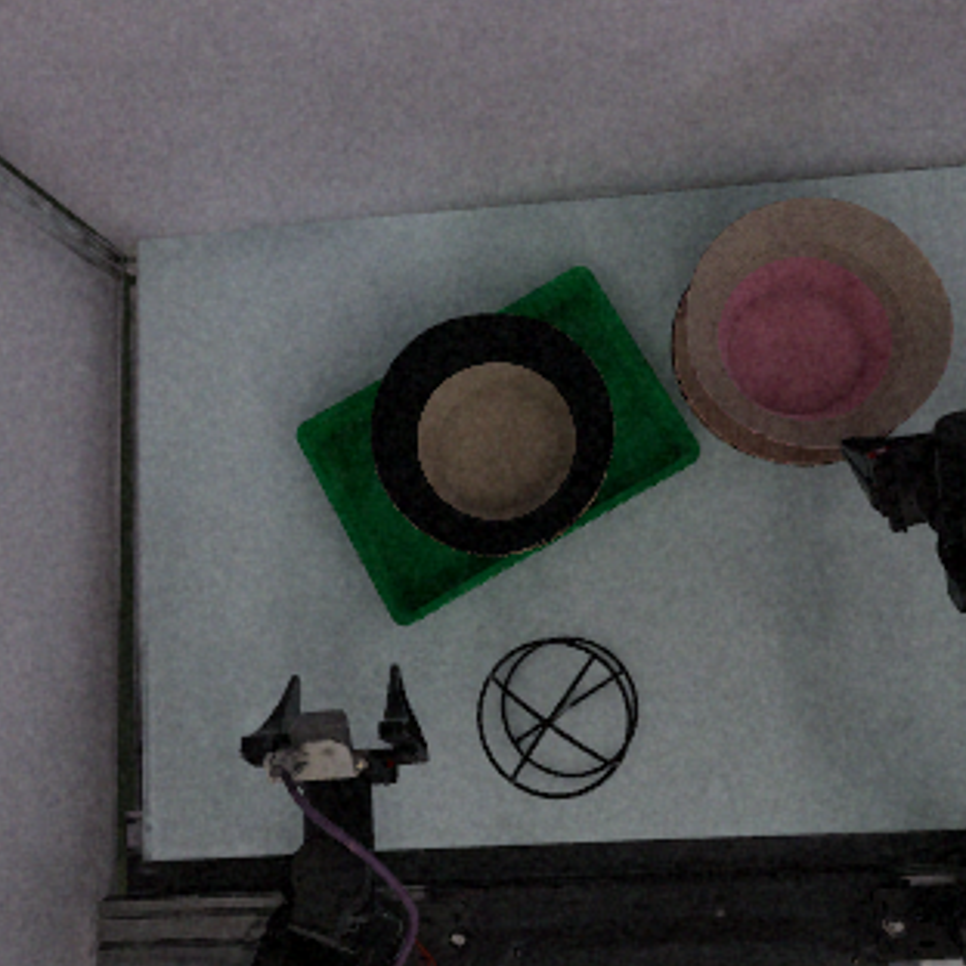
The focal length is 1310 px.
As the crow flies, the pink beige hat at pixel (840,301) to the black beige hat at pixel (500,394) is 0.37 meters.
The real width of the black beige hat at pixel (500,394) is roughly 0.24 meters.
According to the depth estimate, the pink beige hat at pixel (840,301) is 1.36 meters from the camera.
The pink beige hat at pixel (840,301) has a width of 0.25 meters.
